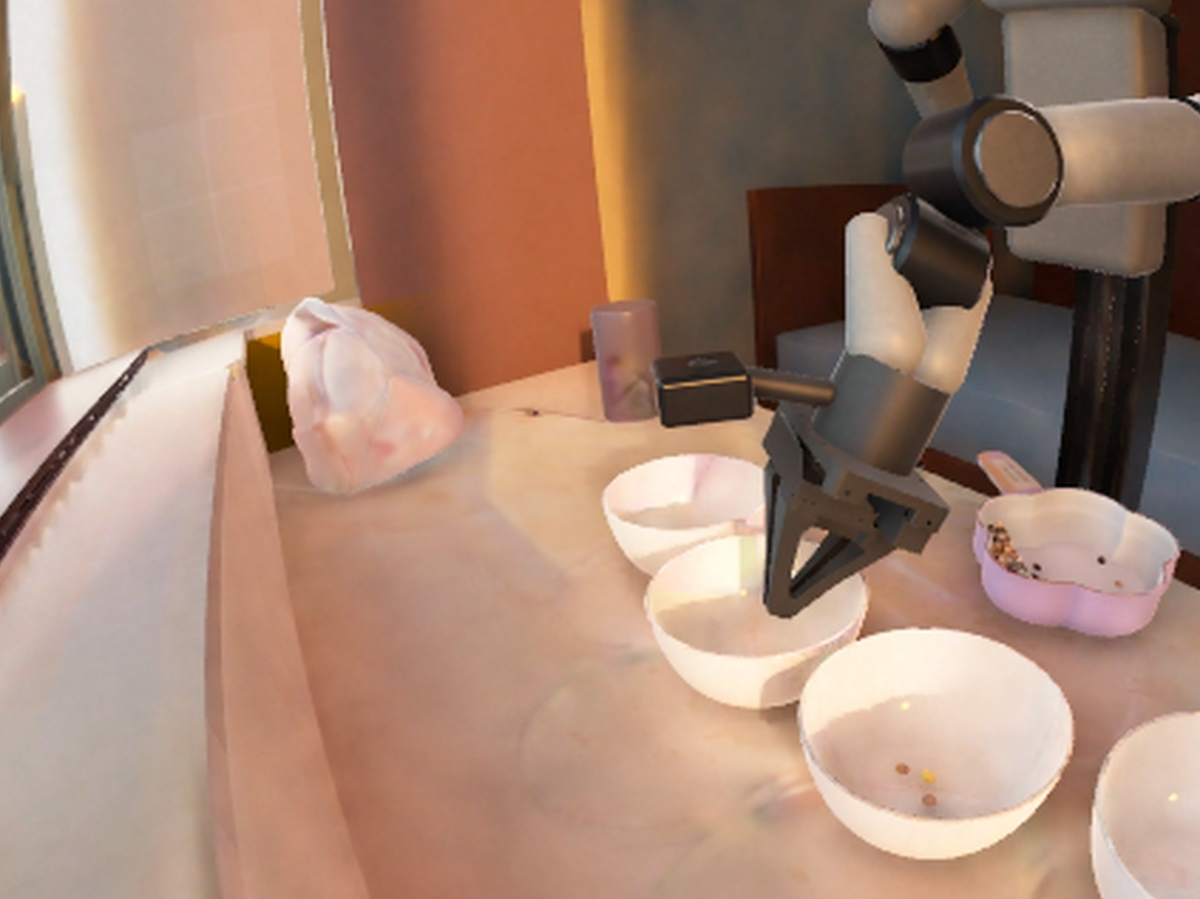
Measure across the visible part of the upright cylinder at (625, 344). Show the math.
Actual span ≈ 13.3 cm
Edge pixels: (625, 300), (625, 422)
Span in pixels = 422 − 300 = 122 px
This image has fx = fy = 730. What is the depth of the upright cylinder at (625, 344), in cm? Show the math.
Depth = focal length × actual span ÷ span in pixels = 730 × 13.3 ÷ 122 = 79.6 cm
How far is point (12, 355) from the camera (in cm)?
56.4
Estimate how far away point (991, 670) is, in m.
0.32
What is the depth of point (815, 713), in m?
0.32
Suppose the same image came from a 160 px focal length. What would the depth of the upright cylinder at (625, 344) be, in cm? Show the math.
Depth = focal length × actual span ÷ span in pixels = 160 × 13.3 ÷ 122 = 17.4 cm
